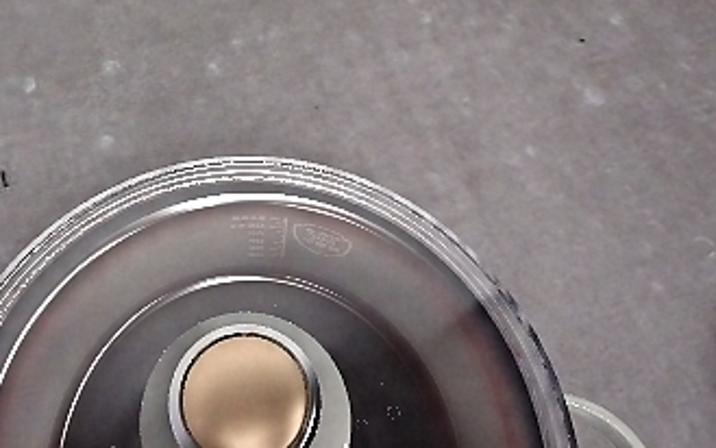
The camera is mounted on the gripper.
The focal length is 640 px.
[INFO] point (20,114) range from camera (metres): 0.434
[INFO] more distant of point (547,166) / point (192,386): point (547,166)
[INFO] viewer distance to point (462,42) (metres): 0.520
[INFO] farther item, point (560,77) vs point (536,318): point (560,77)
